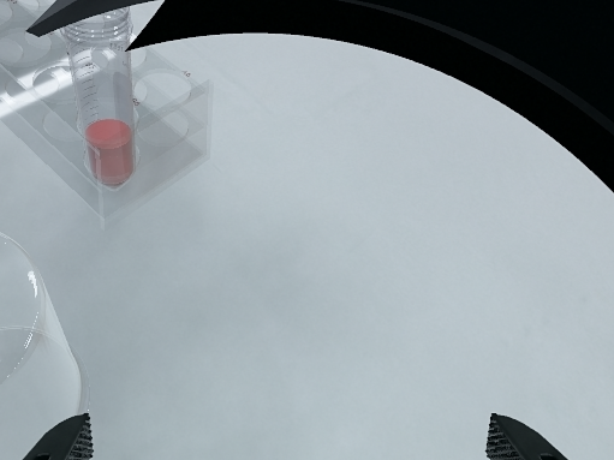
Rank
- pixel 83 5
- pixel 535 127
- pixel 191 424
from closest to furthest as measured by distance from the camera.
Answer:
pixel 83 5 → pixel 191 424 → pixel 535 127

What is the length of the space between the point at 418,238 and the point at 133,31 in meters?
0.27

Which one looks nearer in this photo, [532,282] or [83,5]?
[83,5]

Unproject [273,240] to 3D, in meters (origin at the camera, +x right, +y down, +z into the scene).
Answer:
(-0.021, 0.006, 0.311)

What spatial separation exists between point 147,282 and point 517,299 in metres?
0.22

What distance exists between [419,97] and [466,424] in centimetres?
24.4

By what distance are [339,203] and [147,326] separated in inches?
5.61

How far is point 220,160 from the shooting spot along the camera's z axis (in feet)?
1.10

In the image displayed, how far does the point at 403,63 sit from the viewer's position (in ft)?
1.43

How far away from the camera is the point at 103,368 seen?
0.25 meters

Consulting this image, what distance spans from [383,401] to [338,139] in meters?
0.18

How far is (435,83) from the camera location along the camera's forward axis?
430mm

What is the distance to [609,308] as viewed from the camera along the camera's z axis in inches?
13.35

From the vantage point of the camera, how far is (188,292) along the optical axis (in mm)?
280

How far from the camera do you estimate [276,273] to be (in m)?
0.30

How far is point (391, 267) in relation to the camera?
0.32m

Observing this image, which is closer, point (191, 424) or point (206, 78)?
point (191, 424)

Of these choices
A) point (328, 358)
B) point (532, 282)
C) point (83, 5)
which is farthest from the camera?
point (532, 282)

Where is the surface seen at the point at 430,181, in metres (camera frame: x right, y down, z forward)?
(0.084, -0.034, 0.366)

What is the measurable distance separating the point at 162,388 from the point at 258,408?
47 mm

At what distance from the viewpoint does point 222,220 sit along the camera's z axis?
0.31 meters

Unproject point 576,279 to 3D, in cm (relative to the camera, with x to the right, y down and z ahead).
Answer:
(16.6, 3.0, 34.6)
